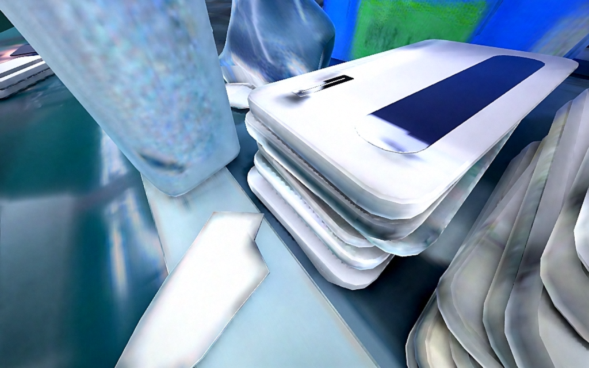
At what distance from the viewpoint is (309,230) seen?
0.238 ft

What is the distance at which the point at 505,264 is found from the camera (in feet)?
0.147

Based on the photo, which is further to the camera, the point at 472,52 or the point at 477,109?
the point at 472,52

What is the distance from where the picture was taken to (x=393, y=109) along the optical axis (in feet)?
0.198

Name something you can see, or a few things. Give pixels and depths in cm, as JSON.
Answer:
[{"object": "white rectangular slab", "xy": [362, 119], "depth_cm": 5.7}, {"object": "white paper scrap", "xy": [222, 241], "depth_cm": 7.7}]

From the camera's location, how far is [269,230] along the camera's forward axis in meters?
0.081

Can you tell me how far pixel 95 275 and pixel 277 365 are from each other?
0.093 metres

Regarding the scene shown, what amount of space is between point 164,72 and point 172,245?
7.2cm

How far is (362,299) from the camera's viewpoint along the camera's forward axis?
7.0cm

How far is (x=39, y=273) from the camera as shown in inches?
3.19

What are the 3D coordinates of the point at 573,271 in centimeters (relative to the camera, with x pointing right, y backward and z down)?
(4.5, -2.8, 1.4)

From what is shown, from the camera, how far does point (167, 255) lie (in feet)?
0.248

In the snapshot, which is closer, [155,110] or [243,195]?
[155,110]

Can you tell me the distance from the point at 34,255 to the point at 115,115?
9.5cm

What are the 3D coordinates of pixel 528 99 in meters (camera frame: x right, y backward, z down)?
(0.086, -0.063, -0.031)

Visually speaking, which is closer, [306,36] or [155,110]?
[155,110]

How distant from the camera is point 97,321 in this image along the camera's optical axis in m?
0.068

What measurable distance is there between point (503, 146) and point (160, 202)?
0.238 meters
